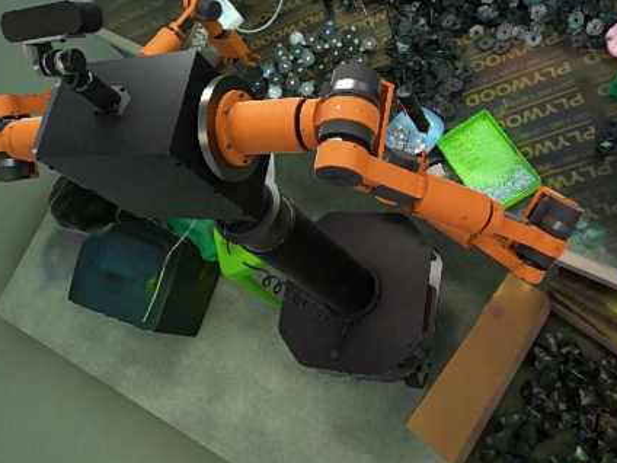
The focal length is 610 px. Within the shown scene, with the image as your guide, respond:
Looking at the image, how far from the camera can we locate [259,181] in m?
1.117

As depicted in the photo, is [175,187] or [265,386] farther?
[265,386]

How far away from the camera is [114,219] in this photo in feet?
8.874

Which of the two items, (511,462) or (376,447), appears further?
(376,447)

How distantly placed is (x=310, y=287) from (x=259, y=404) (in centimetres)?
90.5

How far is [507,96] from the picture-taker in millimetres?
1567

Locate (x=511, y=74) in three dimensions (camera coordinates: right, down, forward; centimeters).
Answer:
(52.4, -40.4, 158.4)

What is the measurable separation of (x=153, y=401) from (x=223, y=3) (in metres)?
1.583

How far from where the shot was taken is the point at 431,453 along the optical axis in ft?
6.649

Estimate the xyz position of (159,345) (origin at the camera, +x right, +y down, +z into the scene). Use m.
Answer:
(-0.638, 0.488, 2.625)

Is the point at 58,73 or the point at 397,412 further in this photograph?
the point at 397,412

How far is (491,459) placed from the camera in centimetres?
146.7

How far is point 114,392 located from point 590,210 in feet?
6.780

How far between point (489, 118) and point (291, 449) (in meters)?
1.372

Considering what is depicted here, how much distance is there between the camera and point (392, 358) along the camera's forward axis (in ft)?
5.823

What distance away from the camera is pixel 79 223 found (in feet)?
9.166

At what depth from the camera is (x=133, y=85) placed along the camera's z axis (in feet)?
3.179
